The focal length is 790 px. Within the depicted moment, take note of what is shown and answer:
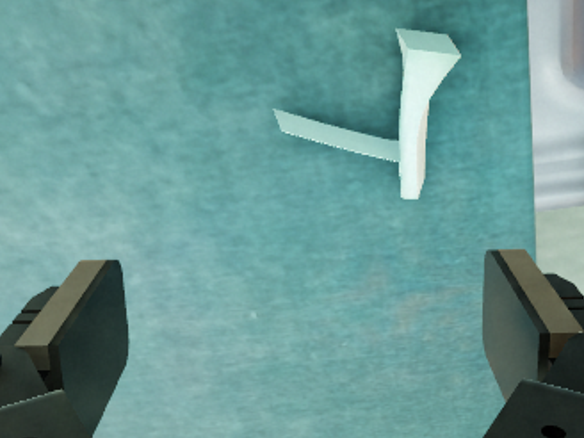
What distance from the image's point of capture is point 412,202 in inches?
14.67

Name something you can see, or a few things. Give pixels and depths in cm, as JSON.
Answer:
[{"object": "pale bent strip", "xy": [310, 129], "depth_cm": 33.6}]

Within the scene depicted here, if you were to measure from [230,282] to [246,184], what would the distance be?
6.8cm

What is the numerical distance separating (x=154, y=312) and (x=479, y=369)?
18.7 centimetres

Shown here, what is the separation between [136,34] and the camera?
317 mm

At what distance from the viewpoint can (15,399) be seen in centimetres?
10.2

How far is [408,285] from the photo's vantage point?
16.21 inches

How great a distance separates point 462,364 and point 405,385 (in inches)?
1.47

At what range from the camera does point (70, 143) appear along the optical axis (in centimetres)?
35.5

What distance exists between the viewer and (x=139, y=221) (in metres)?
0.39

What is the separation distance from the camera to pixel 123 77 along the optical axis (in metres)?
0.33

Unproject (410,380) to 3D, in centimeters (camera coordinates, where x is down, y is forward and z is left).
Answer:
(9.3, 46.6, -6.9)

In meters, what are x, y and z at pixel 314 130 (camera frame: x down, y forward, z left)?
(-0.038, 0.336, -0.010)

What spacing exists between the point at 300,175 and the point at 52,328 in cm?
24.7

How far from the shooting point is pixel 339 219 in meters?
0.38
